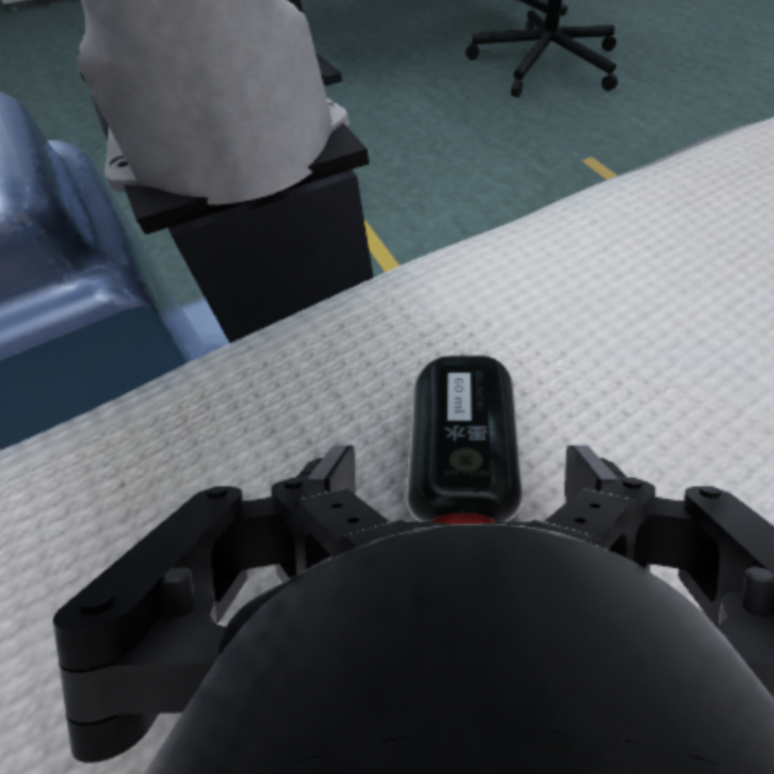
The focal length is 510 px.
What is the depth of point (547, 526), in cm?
9.8
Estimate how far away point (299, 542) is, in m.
0.119
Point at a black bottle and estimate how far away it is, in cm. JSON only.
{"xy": [474, 465], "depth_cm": 21.4}
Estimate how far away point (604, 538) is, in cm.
10.1
